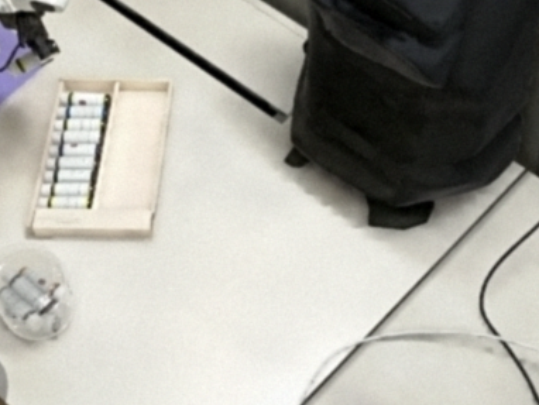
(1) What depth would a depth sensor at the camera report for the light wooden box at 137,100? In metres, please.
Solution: 1.93 meters from the camera.
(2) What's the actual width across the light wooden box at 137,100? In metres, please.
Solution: Somewhere near 0.19 meters.
